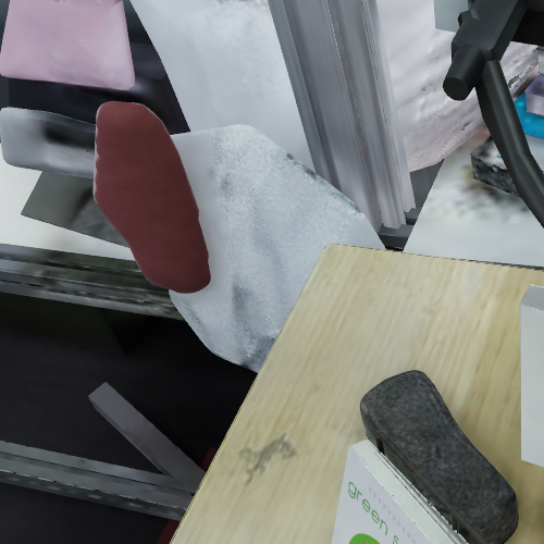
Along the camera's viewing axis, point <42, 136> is 1042 millimeters out.
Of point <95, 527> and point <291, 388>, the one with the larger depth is point <95, 527>.
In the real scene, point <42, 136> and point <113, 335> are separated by 780 millimeters, point to point.
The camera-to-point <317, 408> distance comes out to 661 millimeters.
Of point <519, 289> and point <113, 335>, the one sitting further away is point <113, 335>.
